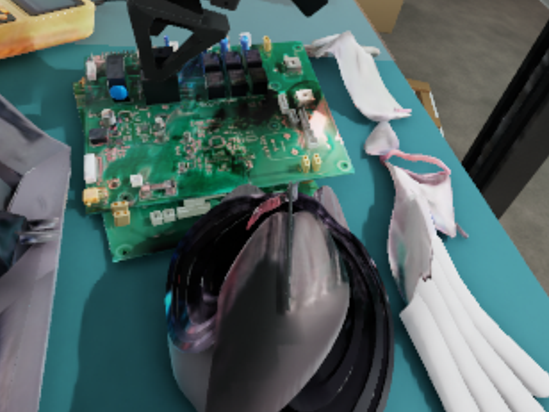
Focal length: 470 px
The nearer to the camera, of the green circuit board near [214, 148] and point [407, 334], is point [407, 334].
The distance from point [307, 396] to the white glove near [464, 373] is 0.125m.
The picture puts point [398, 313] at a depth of 0.334m.
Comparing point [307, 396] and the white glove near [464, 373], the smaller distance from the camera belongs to point [307, 396].
